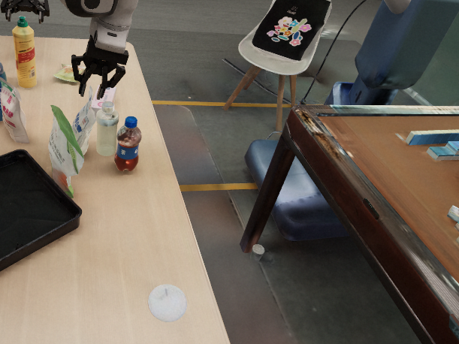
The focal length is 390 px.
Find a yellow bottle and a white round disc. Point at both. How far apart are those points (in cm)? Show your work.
Yellow bottle: at (22, 48), depth: about 119.0 cm
White round disc: at (171, 298), depth: about 76.4 cm
Gap in the image plane: about 74.3 cm
Depth gap = 119.0 - 76.4 = 42.6 cm
Distance = sqrt(gap in the image plane^2 + depth gap^2) = sqrt(74.3^2 + 42.6^2) = 85.6 cm
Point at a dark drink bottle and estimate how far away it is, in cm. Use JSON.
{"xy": [129, 145], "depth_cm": 97.0}
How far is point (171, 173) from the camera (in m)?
1.056
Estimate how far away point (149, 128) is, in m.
1.207
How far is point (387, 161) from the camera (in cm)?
121.5
